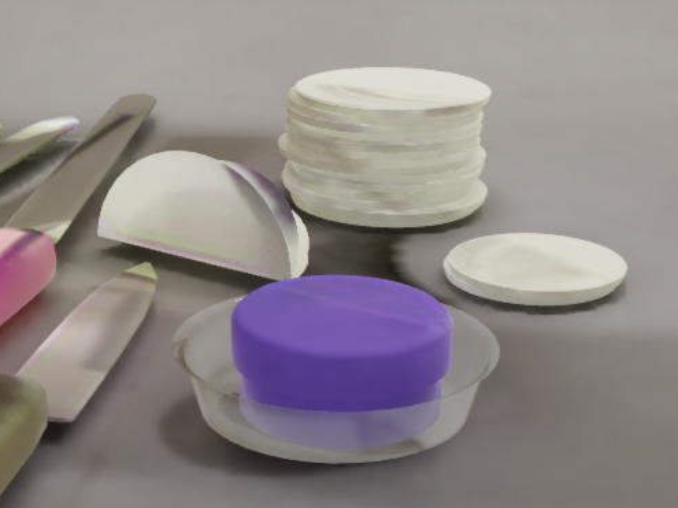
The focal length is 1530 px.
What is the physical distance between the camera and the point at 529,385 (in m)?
0.300

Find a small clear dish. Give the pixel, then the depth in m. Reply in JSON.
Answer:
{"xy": [311, 434], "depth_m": 0.257}

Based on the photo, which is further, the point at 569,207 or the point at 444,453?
the point at 569,207

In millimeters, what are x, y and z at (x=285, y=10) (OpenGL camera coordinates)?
(-24, 110, -690)

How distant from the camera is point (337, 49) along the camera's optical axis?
23.89 inches

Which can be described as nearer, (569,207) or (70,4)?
(569,207)

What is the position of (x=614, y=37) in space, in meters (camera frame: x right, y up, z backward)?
(0.115, 0.090, -0.641)

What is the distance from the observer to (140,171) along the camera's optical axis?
0.357 meters

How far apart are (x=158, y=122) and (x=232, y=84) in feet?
0.199

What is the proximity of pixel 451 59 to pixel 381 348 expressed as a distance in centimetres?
34.7

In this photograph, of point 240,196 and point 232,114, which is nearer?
point 240,196

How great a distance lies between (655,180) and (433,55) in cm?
17.9

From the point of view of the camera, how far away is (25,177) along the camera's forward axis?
0.430m

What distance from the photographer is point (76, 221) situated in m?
0.393

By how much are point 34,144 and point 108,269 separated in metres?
0.089

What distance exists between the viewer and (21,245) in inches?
12.90

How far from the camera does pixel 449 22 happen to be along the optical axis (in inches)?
26.28

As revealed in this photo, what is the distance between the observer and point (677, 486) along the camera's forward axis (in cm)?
26.0
